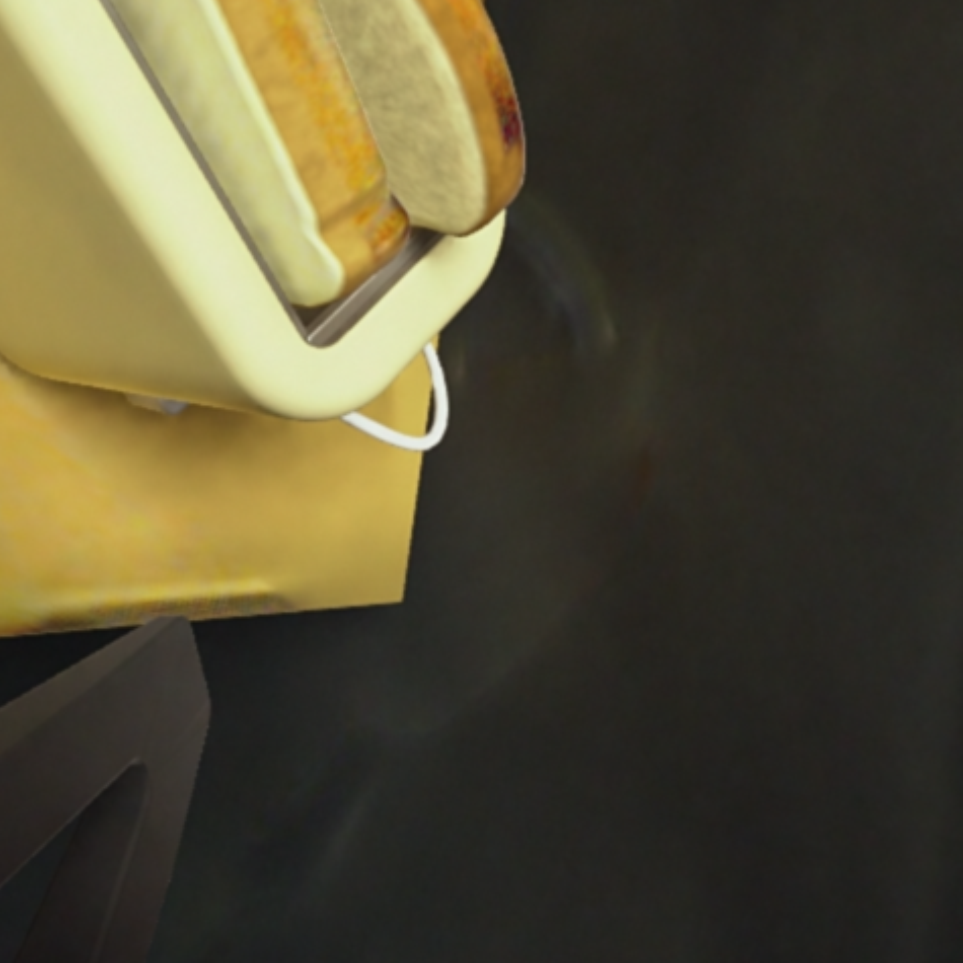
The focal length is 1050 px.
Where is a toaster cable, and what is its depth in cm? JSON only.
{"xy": [363, 420], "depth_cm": 40.3}
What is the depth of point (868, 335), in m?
0.377
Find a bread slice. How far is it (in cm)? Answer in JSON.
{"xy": [288, 163], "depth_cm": 26.6}
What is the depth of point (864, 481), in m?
0.368
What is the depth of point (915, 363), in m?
0.359
